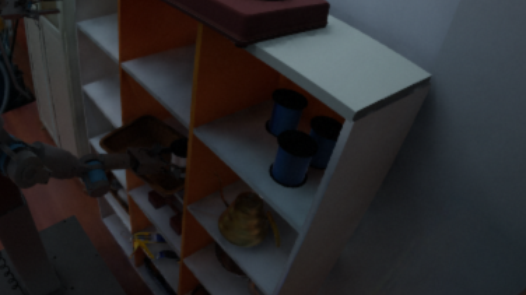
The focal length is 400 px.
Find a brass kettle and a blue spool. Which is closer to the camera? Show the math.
Brass kettle: pixel (230, 222), depth ≈ 110.4 cm
Blue spool: pixel (297, 154), depth ≈ 81.5 cm
Depths: 81.5 < 110.4
Closer: blue spool
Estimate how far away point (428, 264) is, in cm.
92.9
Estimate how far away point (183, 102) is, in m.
1.063
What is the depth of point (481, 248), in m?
0.778
